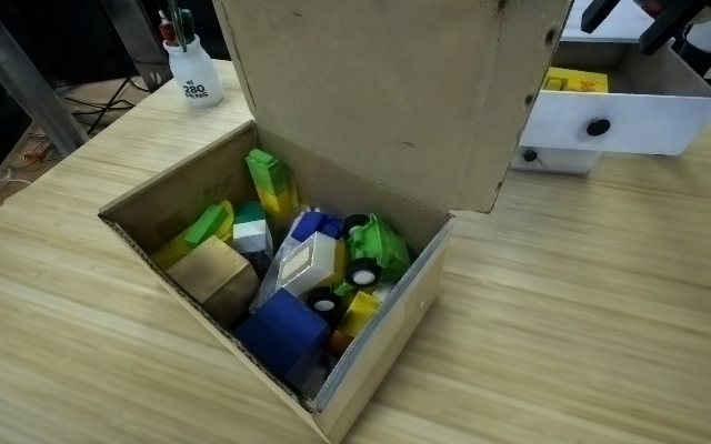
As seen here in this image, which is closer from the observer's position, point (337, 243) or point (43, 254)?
point (337, 243)

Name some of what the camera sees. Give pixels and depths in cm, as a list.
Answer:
- small green bar (210, 218): 32.6 cm
- white jar (199, 94): 53.8 cm
- green toy (376, 263): 25.2 cm

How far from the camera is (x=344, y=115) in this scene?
24.6cm

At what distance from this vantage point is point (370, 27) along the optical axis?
18.4 cm

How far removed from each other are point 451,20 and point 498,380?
0.261 meters

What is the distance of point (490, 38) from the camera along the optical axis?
0.498 ft

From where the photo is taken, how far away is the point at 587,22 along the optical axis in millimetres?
234

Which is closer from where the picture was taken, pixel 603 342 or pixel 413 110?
pixel 413 110

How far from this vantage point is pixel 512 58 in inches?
5.92

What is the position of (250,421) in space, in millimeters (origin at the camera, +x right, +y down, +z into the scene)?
(-81, 155, 260)

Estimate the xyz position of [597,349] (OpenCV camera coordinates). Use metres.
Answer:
(0.206, 0.108, 0.286)

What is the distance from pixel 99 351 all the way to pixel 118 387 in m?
0.044

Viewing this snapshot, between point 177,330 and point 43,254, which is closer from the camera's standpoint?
point 177,330

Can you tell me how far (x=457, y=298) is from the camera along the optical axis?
32.1 centimetres

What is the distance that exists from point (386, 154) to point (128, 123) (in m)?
0.502

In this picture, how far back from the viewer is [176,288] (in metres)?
0.218

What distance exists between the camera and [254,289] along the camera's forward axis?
0.307m

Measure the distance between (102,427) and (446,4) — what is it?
36.8cm
